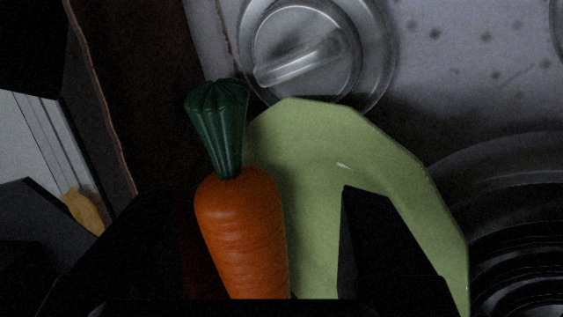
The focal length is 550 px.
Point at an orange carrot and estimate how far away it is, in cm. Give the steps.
Position in the image: (236, 217)
Endpoints: (194, 198), (276, 184)
Apparent size = sqrt((276 - 194)^2 + (198 - 184)^2) = 83 px
Real size: about 2.8 cm
Depth = focal length * real size / apparent size = 550 * 2.8 / 83 = 18.6 cm
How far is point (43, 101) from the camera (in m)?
0.21
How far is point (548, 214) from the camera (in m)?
0.16
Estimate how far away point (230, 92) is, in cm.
16.6
